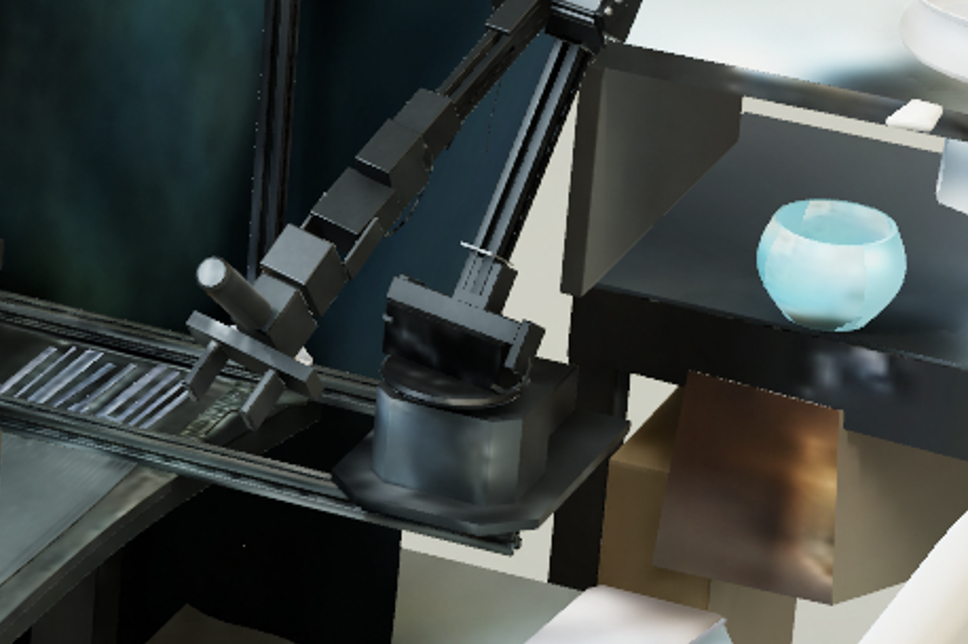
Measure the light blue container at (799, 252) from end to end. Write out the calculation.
Physical size ~ 11.1 cm
Edges: (756, 264), (906, 264)
Size in pixels = 906 - 756 = 150 px
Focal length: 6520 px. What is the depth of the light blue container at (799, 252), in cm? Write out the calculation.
Depth = focal length * physical size / size in pixels = 6520 * 11.1 / 150 = 482.5 cm
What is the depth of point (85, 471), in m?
4.555
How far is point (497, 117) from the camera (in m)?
4.683
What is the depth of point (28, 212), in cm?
484.7
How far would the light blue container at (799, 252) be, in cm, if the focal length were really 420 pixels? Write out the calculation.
Depth = focal length * physical size / size in pixels = 420 * 11.1 / 150 = 31.1 cm
